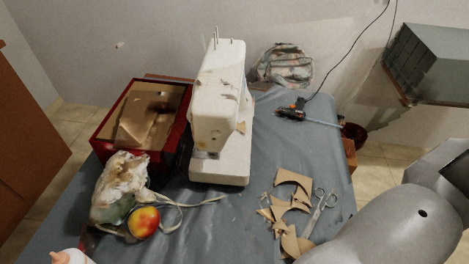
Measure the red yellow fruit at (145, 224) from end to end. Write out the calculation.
Real size ≈ 7.0 cm
Edge pixels: (138, 209), (151, 236)
Apparent size = √((151 - 138)² + (236 - 209)²) = 30 px
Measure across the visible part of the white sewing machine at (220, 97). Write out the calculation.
Real size ≈ 41.4 cm
Edge pixels: (215, 183), (225, 38)
Apparent size = √((225 - 215)² + (183 - 38)²) = 145 px
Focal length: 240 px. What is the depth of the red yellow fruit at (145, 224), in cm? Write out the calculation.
Distance = focal length × real size / apparent size = 240 × 7.0 / 30 = 56.0 cm
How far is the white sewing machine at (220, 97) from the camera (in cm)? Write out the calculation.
Distance = focal length × real size / apparent size = 240 × 41.4 / 145 = 68.5 cm
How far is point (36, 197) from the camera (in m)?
1.52
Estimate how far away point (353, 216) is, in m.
0.34
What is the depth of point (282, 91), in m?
1.00
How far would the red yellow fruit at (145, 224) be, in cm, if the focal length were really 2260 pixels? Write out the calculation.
Distance = focal length × real size / apparent size = 2260 × 7.0 / 30 = 527.3 cm
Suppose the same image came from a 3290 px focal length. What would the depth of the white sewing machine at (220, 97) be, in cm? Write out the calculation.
Distance = focal length × real size / apparent size = 3290 × 41.4 / 145 = 939.4 cm
